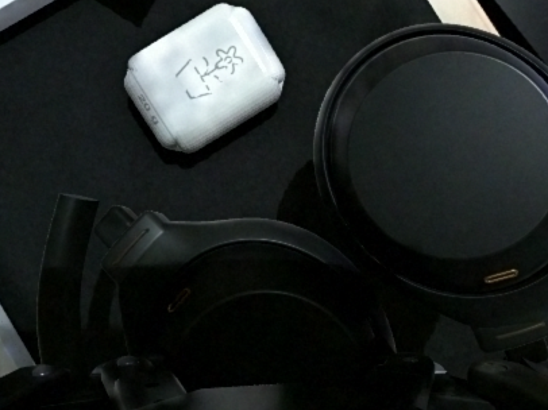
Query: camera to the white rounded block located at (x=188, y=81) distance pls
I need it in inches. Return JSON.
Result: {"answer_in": 9.0}
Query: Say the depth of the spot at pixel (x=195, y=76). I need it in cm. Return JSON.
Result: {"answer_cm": 22.8}
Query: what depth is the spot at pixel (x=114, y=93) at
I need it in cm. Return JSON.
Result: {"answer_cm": 25.0}
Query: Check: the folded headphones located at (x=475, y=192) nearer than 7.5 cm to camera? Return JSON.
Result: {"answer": false}
